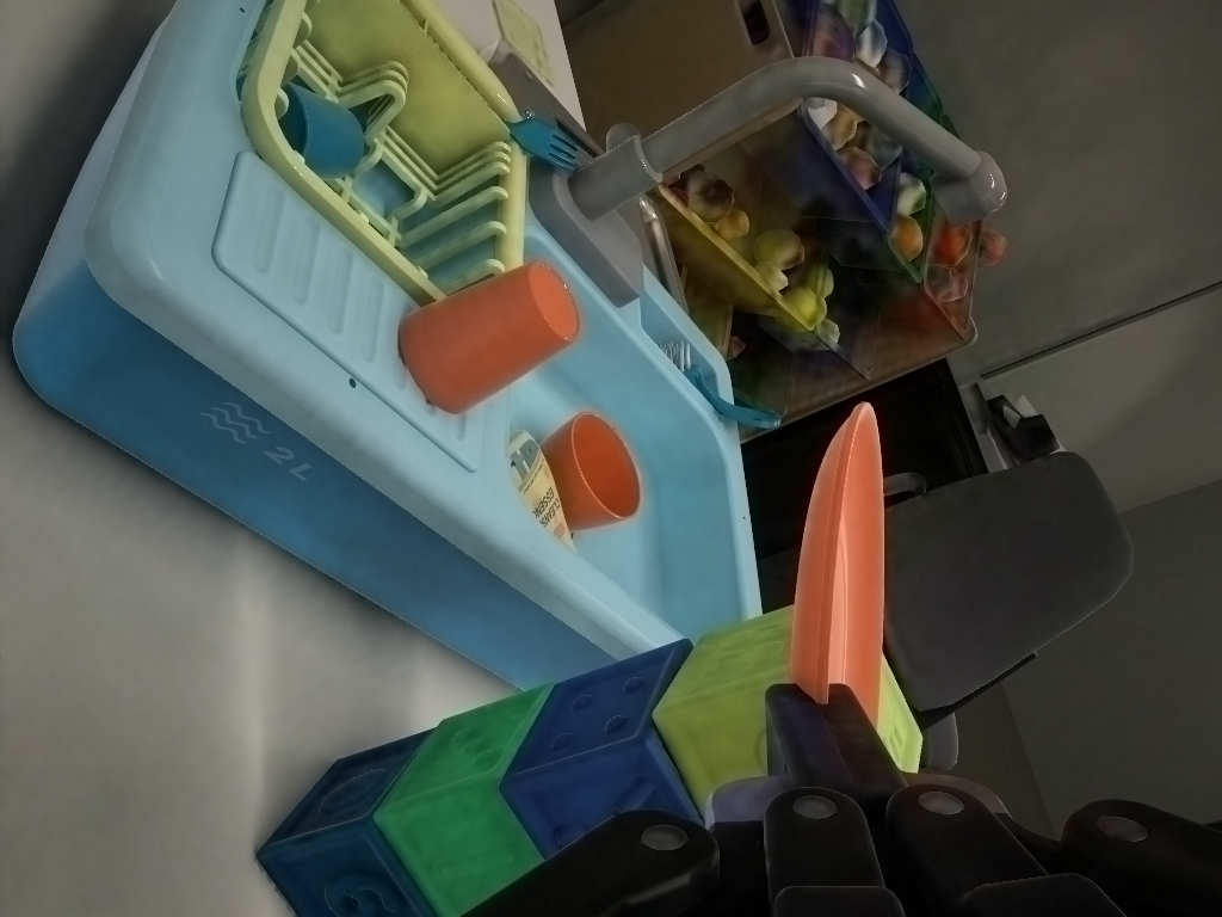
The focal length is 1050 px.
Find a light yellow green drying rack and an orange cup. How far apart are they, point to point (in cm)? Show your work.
Light yellow green drying rack: pixel (437, 114), depth ≈ 49.2 cm
Orange cup: pixel (514, 324), depth ≈ 34.8 cm
Offset across the image ≈ 12.7 cm
Depth offset = 49.2 − 34.8 = 14.4 cm
Straight-line distance = √(offset across the image² + depth offset²) = √(12.7² + 14.4²) = 19.2 cm
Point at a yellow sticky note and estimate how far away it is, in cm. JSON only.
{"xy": [519, 24], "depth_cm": 86.5}
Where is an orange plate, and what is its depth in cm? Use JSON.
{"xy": [855, 579], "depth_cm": 23.7}
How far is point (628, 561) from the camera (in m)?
0.585
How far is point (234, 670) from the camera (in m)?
0.378
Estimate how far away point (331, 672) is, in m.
0.418
